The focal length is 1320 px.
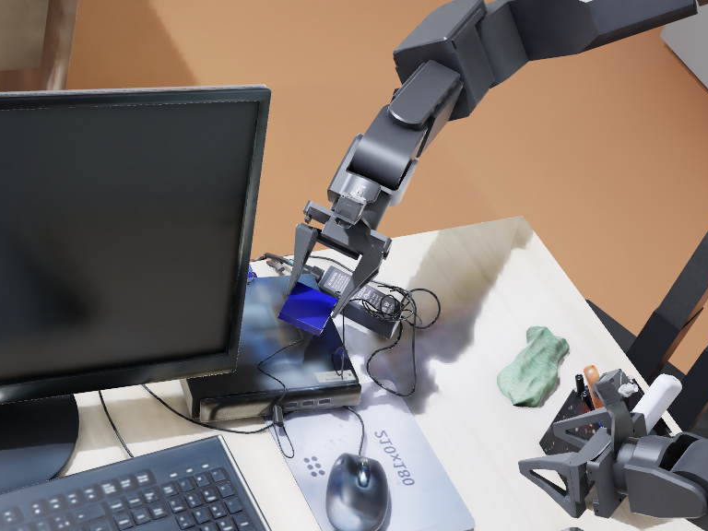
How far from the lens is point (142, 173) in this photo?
125.5cm

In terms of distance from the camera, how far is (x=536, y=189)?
3146 mm

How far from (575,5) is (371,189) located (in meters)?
0.401

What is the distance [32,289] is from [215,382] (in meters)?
0.260

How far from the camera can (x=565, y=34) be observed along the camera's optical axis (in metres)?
1.665

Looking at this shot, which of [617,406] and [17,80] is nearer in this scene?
[617,406]

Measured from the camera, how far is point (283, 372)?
1.483 metres

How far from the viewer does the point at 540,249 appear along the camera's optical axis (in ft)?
5.968

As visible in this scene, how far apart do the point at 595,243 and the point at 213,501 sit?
6.136 ft

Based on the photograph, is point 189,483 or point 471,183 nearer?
point 189,483

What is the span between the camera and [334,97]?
3.174 metres

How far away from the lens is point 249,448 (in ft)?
4.734

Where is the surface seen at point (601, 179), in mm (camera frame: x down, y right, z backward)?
(-213, 611, -3249)

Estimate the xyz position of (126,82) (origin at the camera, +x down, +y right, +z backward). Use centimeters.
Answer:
(-41.5, -51.5, -299.4)

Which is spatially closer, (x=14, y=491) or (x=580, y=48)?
(x=14, y=491)

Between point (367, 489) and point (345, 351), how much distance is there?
0.191 metres

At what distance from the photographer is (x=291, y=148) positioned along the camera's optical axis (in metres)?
2.995
